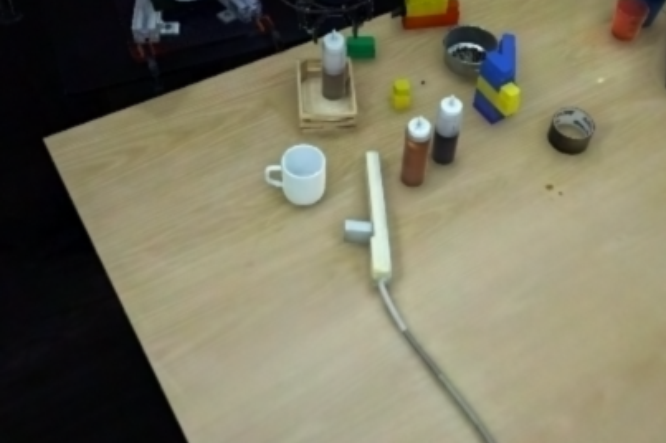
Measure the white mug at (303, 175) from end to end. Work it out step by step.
Physical span ~ 10.3 cm
Endpoints: (282, 155), (322, 194)
Span in pixels = sqrt((322 - 282)**2 + (194 - 155)**2) = 56 px
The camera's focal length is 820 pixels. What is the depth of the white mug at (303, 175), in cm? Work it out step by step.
Depth = focal length * physical span / span in pixels = 820 * 10.3 / 56 = 150.8 cm
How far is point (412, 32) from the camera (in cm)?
184.9
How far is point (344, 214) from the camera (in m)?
1.502
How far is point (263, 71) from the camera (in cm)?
171.9
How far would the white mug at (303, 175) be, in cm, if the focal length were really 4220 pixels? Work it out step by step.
Depth = focal length * physical span / span in pixels = 4220 * 10.3 / 56 = 776.2 cm
